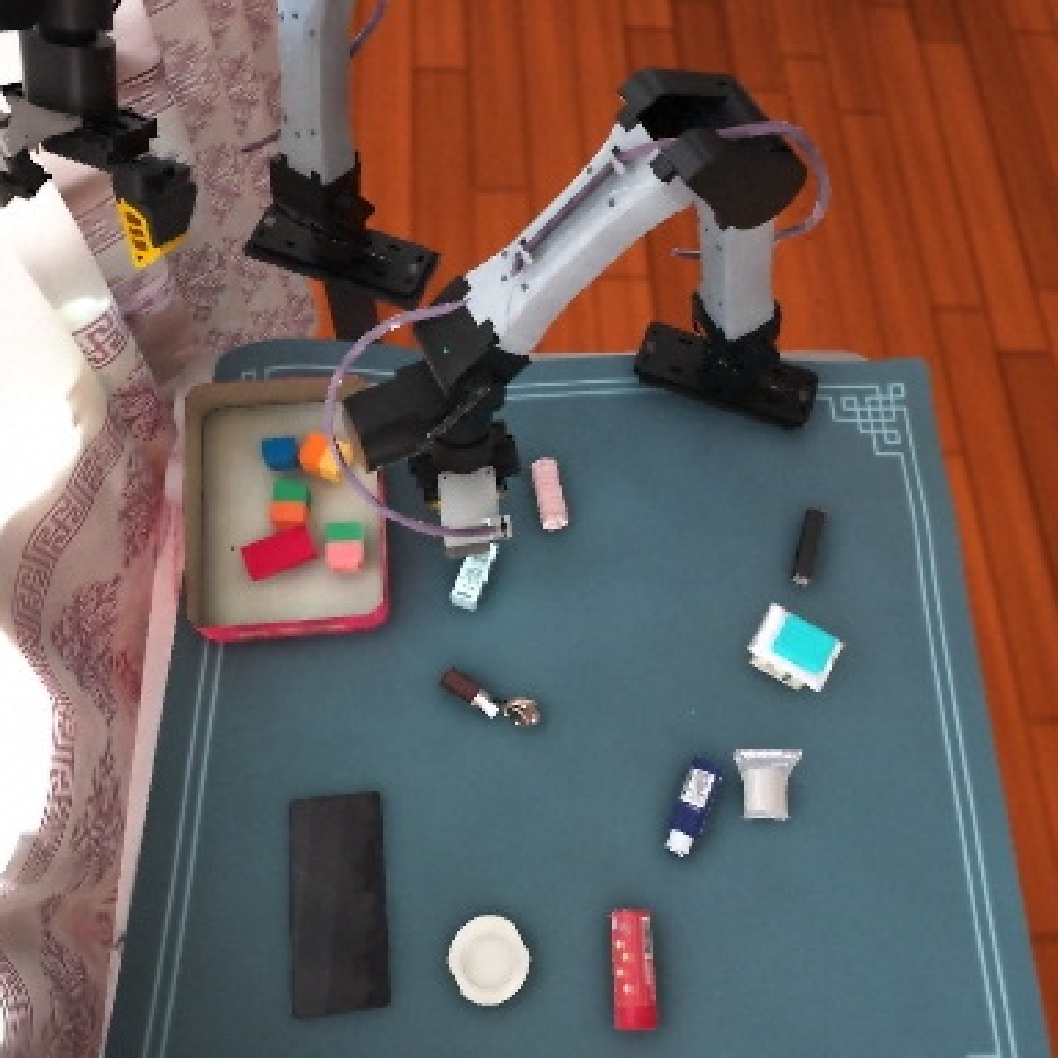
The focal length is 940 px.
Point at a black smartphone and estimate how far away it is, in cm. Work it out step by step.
Position in the image: (345, 907)
Opposite edges: (289, 906), (385, 903)
Size in the image = √((385 - 289)² + (906 - 903)²) = 96 px
Real size ≈ 8.2 cm
Distance = focal length × real size / size in the image = 940 × 8.2 / 96 = 80.3 cm
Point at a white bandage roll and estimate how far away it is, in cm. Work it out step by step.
Position in the image: (764, 789)
Opposite edges: (768, 752), (768, 818)
Size in the image = 818 - 752 = 66 px
Real size ≈ 6.0 cm
Distance = focal length × real size / size in the image = 940 × 6.0 / 66 = 85.5 cm
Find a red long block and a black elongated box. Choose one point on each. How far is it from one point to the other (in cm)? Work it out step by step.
Red long block: pixel (296, 549), depth ≈ 91.0 cm
Black elongated box: pixel (814, 519), depth ≈ 98.0 cm
Offset across the image ≈ 52.5 cm
Depth offset = 98.0 - 91.0 = 7.0 cm
Distance = √(offset across the image² + depth offset²) = √(52.5² + 7.0²) = 53.0 cm
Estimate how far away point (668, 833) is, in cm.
86.3
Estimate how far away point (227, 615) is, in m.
0.91
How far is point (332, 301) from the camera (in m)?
1.14
